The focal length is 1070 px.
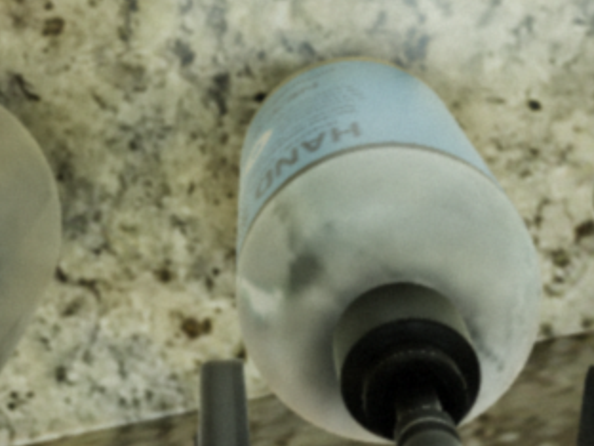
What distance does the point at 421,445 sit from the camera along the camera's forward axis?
172 mm

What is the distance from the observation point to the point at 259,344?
0.226 meters

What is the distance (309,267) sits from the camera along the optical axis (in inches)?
8.48

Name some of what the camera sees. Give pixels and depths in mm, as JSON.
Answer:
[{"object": "soap pump bottle", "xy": [387, 212], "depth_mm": 214}]

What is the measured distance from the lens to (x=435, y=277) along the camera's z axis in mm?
214

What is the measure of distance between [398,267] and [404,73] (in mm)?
114

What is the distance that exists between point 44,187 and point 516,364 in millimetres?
140

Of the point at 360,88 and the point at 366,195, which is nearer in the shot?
the point at 366,195

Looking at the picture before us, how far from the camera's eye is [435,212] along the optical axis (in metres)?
0.215

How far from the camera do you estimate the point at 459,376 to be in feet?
0.637

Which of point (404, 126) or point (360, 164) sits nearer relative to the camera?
point (360, 164)

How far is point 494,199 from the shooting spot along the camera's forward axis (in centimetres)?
22.5

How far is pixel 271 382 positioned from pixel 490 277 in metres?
0.052

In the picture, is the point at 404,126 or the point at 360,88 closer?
the point at 404,126

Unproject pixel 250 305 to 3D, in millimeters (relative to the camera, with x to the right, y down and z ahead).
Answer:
(-10, 18, 226)

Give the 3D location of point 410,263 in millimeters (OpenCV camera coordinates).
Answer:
(22, 8, 213)

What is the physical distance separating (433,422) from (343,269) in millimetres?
44

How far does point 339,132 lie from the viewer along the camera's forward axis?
0.247 metres
